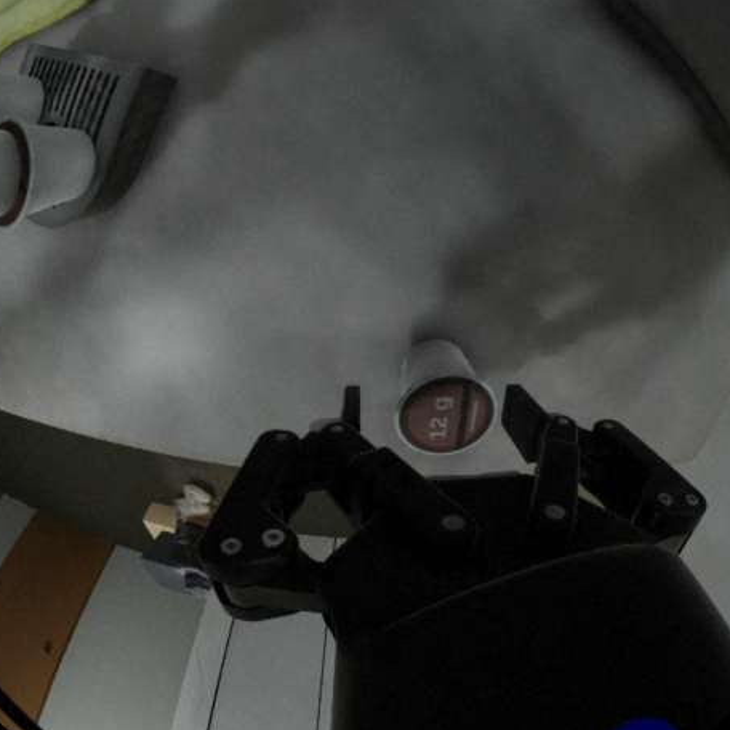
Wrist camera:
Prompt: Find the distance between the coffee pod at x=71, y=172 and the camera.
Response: 9.9 cm

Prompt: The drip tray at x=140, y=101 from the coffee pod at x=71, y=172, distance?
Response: 4.5 cm

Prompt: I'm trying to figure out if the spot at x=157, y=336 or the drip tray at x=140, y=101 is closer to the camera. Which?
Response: The drip tray at x=140, y=101

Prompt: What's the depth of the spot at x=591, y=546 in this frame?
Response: 6.6 cm

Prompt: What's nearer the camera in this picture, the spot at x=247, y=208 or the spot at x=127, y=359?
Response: The spot at x=247, y=208

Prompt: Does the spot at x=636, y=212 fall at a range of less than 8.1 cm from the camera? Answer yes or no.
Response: No

